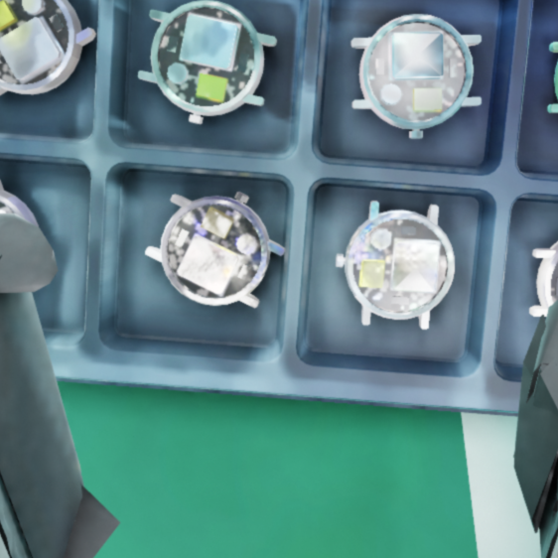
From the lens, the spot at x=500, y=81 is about 26 cm away.
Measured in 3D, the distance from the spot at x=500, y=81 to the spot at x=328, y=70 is 6 cm.
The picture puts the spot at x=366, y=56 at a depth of 26 cm.
